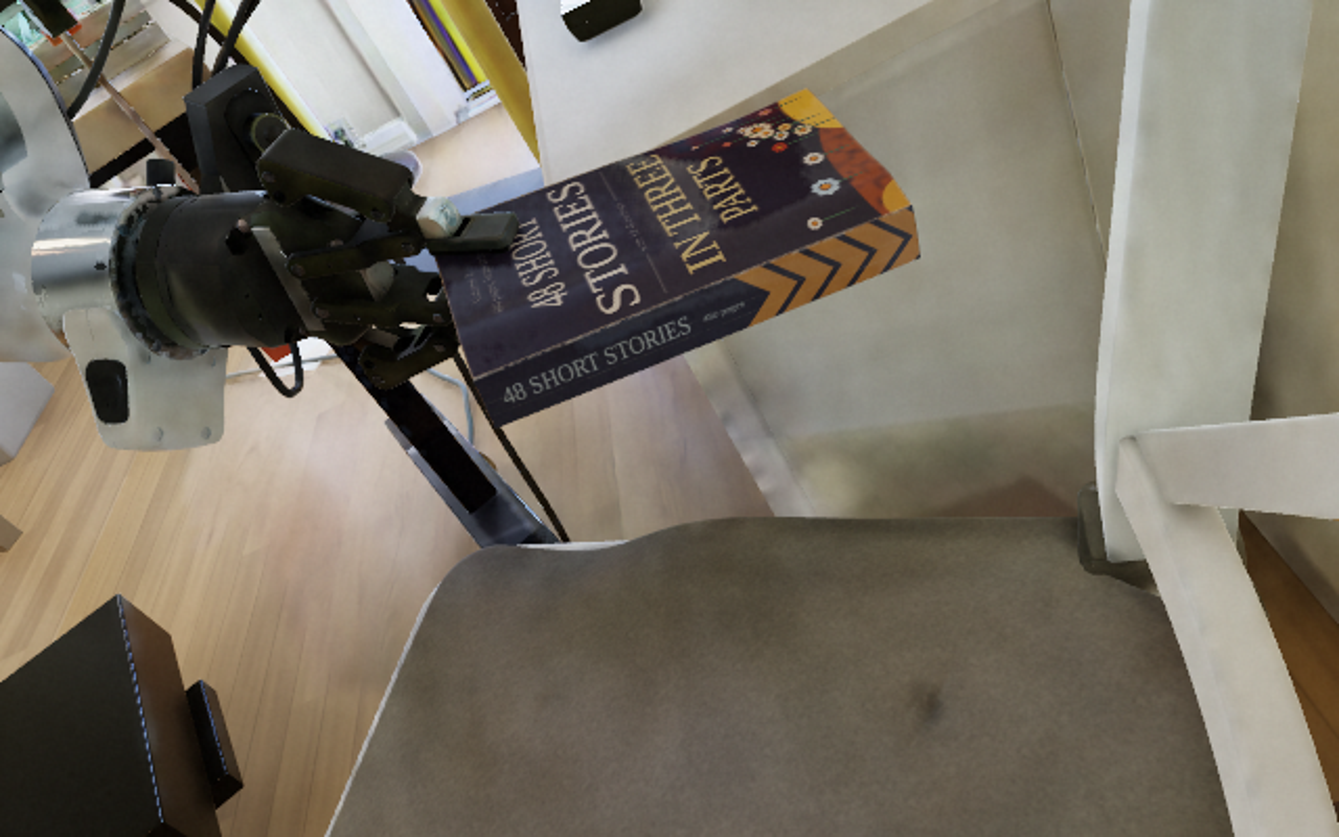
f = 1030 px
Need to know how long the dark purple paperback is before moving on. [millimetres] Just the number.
188
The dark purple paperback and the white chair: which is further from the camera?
dark purple paperback
